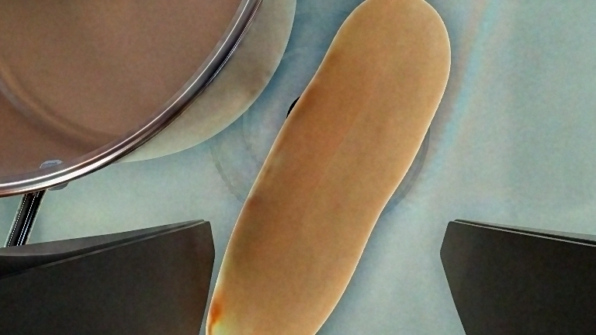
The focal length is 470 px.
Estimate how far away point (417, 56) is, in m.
0.11
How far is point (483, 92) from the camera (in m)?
0.13
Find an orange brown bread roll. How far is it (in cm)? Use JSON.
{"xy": [310, 257], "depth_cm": 10.7}
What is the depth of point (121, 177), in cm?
13.4
